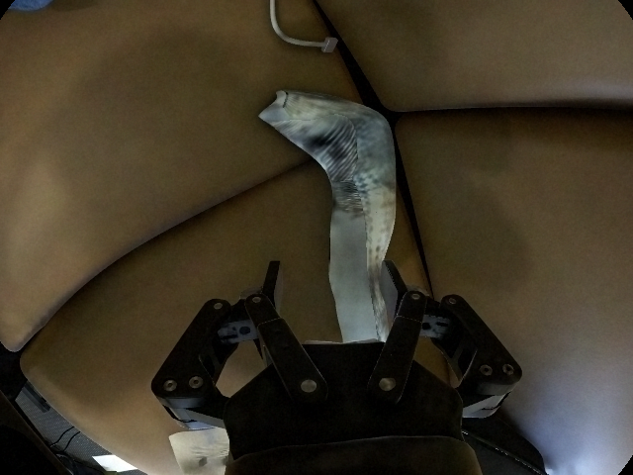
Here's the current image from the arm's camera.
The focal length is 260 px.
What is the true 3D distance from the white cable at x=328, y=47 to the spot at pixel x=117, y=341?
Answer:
around 30.7 centimeters
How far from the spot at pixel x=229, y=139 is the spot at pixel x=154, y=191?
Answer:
around 6.8 centimeters
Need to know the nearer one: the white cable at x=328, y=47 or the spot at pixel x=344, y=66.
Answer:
the white cable at x=328, y=47
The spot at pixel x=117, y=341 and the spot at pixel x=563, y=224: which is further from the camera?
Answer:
the spot at pixel x=117, y=341
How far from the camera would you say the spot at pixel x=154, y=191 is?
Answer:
around 16.8 centimeters
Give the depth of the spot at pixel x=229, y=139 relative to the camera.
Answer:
around 17.6 centimeters
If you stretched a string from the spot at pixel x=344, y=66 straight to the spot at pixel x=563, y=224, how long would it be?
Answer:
around 21.9 centimeters
